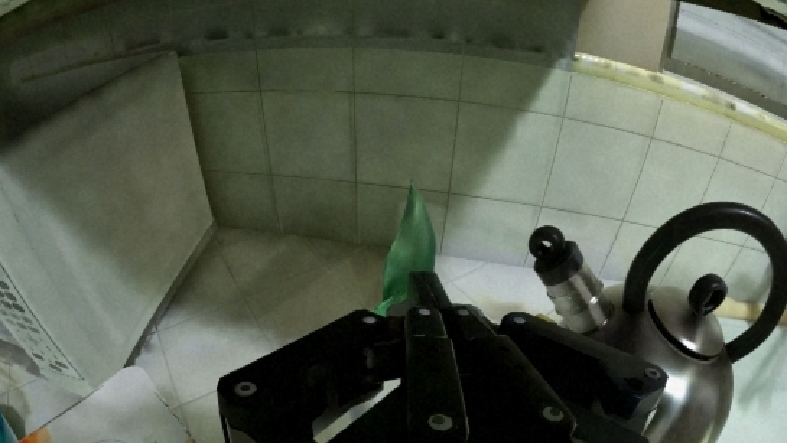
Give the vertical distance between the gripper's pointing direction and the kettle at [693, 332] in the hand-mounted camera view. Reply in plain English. The vertical component of the kettle at [693, 332]'s offset from the gripper axis, in the wrist image, is 43 millimeters down.
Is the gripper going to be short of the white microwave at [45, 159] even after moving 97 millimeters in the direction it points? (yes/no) No
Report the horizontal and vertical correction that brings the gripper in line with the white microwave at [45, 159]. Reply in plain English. Before approaching the white microwave at [45, 159], the arm must first move 253 millimeters left and 66 millimeters up.
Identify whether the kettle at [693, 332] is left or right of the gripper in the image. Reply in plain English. To grasp the kettle at [693, 332], the jaws have to slide right.
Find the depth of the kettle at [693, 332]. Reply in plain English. The kettle at [693, 332] has a depth from the camera of 200 millimeters.
